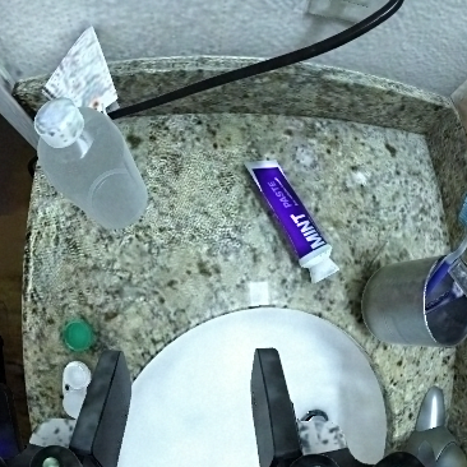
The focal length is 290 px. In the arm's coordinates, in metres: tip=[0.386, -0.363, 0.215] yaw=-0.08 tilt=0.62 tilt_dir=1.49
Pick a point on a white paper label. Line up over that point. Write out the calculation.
White paper label: pixel (87, 83)
Spot straight below the gripper: (197, 323)
Error right in the image ≈ -0.097 m
Error up in the image ≈ 0.202 m
Image right, in the arm's axes = (cos(yaw), sin(yaw)) = (cos(-0.08), sin(-0.08)) = (0.997, -0.080)
Image up, in the arm's axes = (-sin(yaw), cos(yaw)) = (0.080, 0.997)
Move = error right × image right + error up × image up = -0.097 × (0.997, -0.080) + 0.202 × (0.080, 0.997) = (-0.081, 0.209) m
Goal = tip + move = (0.386, -0.363) + (-0.081, 0.209) = (0.305, -0.154) m
Length of the move = √((-0.081)² + 0.209²) = 0.224 m
Lined up to begin with (within 0.02 m)? 0.224 ≥ 0.02, so no
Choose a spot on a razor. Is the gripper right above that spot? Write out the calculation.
Razor: pixel (459, 278)
Spot straight below the gripper: (197, 323)
Error right in the image ≈ 0.223 m
Error up in the image ≈ 0.029 m
Image right, in the arm's axes = (cos(yaw), sin(yaw)) = (cos(-0.08), sin(-0.08)) = (0.997, -0.080)
Image up, in the arm's axes = (-sin(yaw), cos(yaw)) = (0.080, 0.997)
Move = error right × image right + error up × image up = 0.223 × (0.997, -0.080) + 0.029 × (0.080, 0.997) = (0.225, 0.011) m
Goal = tip + move = (0.386, -0.363) + (0.225, 0.011) = (0.611, -0.352) m
Length of the move = √(0.225² + 0.011²) = 0.225 m
Lined up (within 0.02 m)? 0.225 ≥ 0.02, so no
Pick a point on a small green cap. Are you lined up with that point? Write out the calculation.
Small green cap: pixel (78, 340)
Spot straight below the gripper: (197, 323)
Error right in the image ≈ -0.124 m
Error up in the image ≈ -0.024 m
Image right, in the arm's axes = (cos(yaw), sin(yaw)) = (cos(-0.08), sin(-0.08)) = (0.997, -0.080)
Image up, in the arm's axes = (-sin(yaw), cos(yaw)) = (0.080, 0.997)
Move = error right × image right + error up × image up = -0.124 × (0.997, -0.080) + (-0.024) × (0.080, 0.997) = (-0.126, -0.014) m
Goal = tip + move = (0.386, -0.363) + (-0.126, -0.014) = (0.260, -0.377) m
Length of the move = √((-0.126)² + (-0.014)²) = 0.127 m
Lined up (within 0.02 m)? 0.127 ≥ 0.02, so no
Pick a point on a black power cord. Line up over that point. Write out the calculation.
Black power cord: pixel (231, 77)
Spot straight below the gripper: (197, 323)
Error right in the image ≈ 0.023 m
Error up in the image ≈ 0.162 m
Image right, in the arm's axes = (cos(yaw), sin(yaw)) = (cos(-0.08), sin(-0.08)) = (0.997, -0.080)
Image up, in the arm's axes = (-sin(yaw), cos(yaw)) = (0.080, 0.997)
Move = error right × image right + error up × image up = 0.023 × (0.997, -0.080) + 0.162 × (0.080, 0.997) = (0.036, 0.160) m
Goal = tip + move = (0.386, -0.363) + (0.036, 0.160) = (0.422, -0.203) m
Length of the move = √(0.036² + 0.160²) = 0.164 m
Lined up to begin with (within 0.02 m)? 0.164 ≥ 0.02, so no
